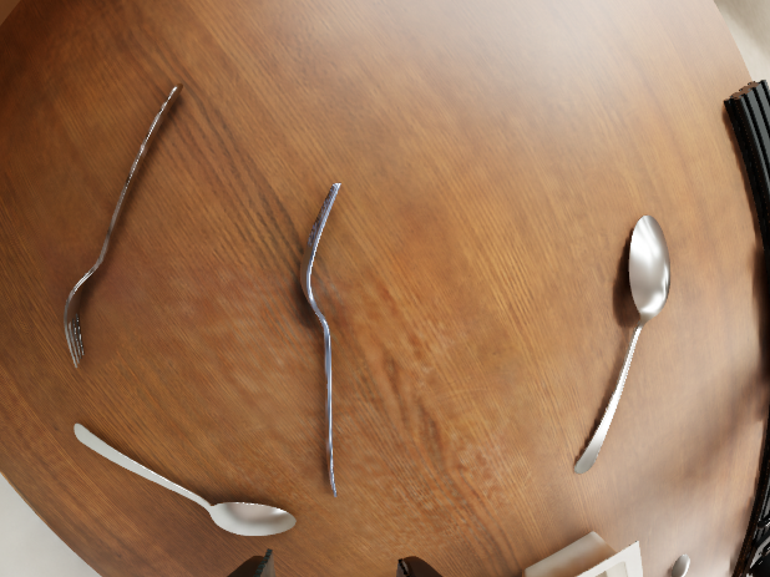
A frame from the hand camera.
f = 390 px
* **the silver fork located at <307, 254> depth from viewpoint (meters):** 0.183
* **the silver spoon located at <649, 290> depth from viewpoint (meters):** 0.177
* **the spot at pixel <769, 248> depth from viewpoint (meters):** 0.170
